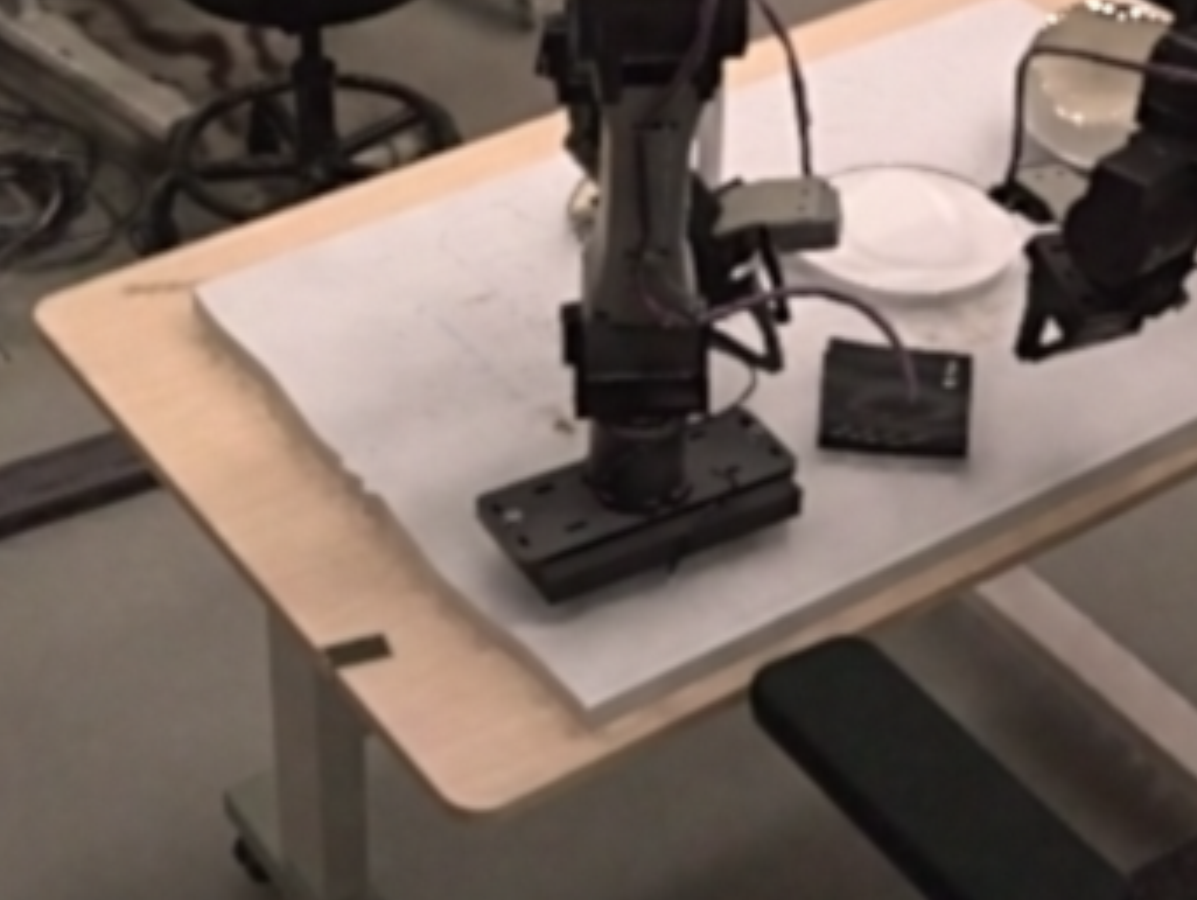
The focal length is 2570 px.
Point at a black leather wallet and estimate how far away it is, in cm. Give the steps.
Pixel: (866, 383)
Edges: (819, 393), (972, 407)
Apparent size = √((972 − 819)² + (407 − 393)²) = 154 px
Actual size ≈ 10.0 cm
Depth = focal length × actual size / apparent size = 2570 × 10.0 / 154 = 166.9 cm
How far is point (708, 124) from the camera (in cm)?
181.2
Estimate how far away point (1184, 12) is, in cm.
151.2
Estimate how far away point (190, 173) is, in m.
2.917
